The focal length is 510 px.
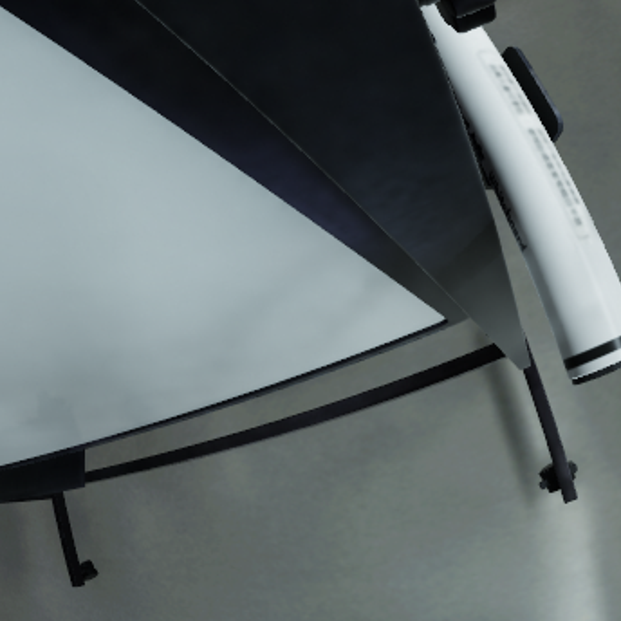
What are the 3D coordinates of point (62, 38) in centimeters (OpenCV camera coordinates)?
(-2.8, -2.9, 4.5)

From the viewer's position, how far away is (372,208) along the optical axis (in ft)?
0.25

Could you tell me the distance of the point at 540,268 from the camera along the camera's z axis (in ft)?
0.28

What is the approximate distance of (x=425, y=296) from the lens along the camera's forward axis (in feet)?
0.64

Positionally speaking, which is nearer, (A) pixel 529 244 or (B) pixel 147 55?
(B) pixel 147 55

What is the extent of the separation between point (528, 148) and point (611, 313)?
0.03 meters

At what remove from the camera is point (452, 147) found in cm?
6.5

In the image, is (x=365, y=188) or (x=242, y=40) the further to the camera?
(x=365, y=188)

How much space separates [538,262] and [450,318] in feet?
0.57

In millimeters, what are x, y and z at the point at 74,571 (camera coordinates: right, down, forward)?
(-624, 716, 1142)

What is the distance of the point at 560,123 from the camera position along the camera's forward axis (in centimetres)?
8.7

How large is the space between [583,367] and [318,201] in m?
0.06

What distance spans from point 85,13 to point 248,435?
70.0cm

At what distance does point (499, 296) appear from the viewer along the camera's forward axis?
0.550 feet

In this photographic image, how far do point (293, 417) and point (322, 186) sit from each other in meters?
0.61

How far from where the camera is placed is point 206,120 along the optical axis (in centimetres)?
6.6

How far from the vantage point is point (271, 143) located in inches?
2.98

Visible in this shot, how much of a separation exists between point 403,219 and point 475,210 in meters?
0.02

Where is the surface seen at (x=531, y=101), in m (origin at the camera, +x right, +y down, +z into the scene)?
(0.047, -0.043, 0.092)

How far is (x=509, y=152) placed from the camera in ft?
0.28

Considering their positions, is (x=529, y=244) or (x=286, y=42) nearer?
(x=286, y=42)
